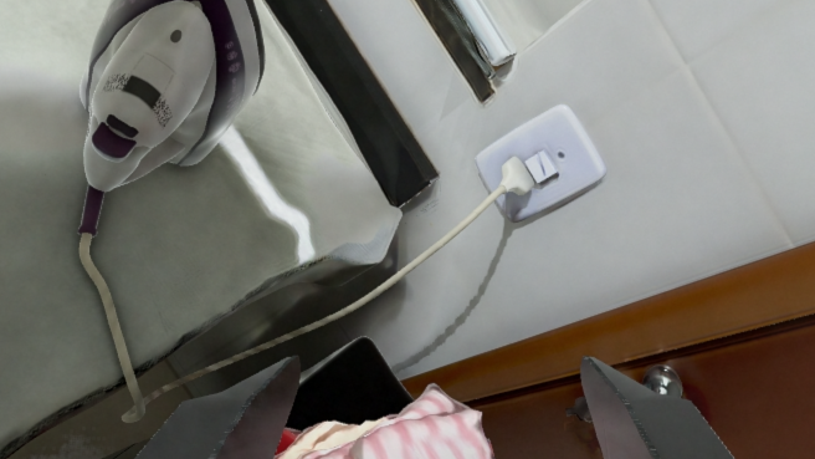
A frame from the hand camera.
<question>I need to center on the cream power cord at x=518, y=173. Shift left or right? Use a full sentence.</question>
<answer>Measured against the claw, the cream power cord at x=518, y=173 lies right.</answer>
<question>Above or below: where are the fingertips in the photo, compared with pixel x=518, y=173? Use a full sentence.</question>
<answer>The fingertips appear below pixel x=518, y=173 in the photo.</answer>
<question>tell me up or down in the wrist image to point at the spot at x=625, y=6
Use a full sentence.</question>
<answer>In my own camera frame, to point at the spot at x=625, y=6 I have to go up.</answer>
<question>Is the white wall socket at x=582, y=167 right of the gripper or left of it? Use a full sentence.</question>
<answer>Aligning the TCP with the white wall socket at x=582, y=167 requires a shift to the right.</answer>
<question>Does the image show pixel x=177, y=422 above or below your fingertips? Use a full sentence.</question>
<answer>Pixel x=177, y=422 appears below the fingertips in the image.</answer>
